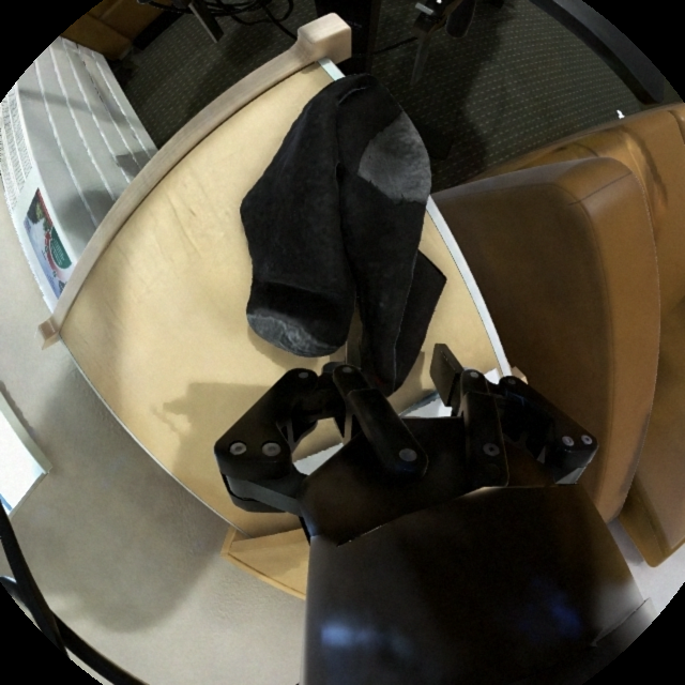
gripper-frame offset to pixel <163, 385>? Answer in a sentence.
The hand-frame displacement from the fingertips to pixel <163, 385> is 18.4 cm to the left, 4.3 cm down and 1.8 cm forward.
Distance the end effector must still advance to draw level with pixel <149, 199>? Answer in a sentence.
Only counting the approach direction, pixel <149, 199> is forward of the fingertip plane by 1.9 cm.
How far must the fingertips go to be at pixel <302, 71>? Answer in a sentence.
Measured at the fingertips, my distance to pixel <302, 71> is 18.9 cm.
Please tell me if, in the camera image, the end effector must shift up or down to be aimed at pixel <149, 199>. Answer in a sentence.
From the wrist cam's viewpoint, getting the tool on pixel <149, 199> means going up.
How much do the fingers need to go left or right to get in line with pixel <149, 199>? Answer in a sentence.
The off-center distance of pixel <149, 199> from the gripper centerline is 16.7 cm to the left.
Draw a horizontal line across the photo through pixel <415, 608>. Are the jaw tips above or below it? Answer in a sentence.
The jaw tips appear above pixel <415, 608> in the photo.
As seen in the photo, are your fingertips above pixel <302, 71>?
No.
